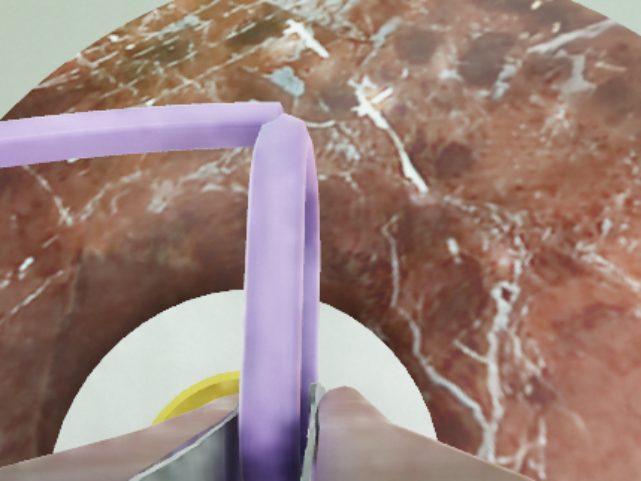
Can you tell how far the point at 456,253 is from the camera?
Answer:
around 18.6 cm
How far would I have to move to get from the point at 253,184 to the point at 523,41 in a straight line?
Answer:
around 12.2 cm
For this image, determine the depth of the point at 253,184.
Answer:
around 9.5 cm
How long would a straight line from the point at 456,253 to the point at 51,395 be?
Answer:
around 8.8 cm
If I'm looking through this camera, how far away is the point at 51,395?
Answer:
around 18.8 cm
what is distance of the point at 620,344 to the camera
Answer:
around 17.6 cm
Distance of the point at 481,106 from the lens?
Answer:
around 19.5 cm
